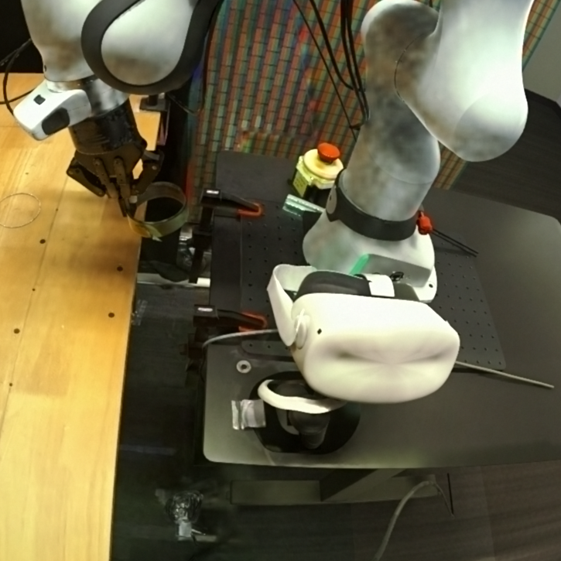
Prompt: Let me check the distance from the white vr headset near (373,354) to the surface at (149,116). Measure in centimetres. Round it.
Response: 70 centimetres

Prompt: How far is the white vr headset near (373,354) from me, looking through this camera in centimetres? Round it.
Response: 43 centimetres

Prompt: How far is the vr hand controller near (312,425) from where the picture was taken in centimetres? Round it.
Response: 50 centimetres

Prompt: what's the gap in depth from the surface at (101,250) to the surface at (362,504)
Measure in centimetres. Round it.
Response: 71 centimetres

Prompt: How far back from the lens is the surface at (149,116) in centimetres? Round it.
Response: 89 centimetres

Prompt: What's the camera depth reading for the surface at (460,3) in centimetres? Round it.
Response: 37 centimetres

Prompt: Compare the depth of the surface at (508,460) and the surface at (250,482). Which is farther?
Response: the surface at (250,482)

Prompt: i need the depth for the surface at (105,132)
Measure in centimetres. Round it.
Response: 47 centimetres

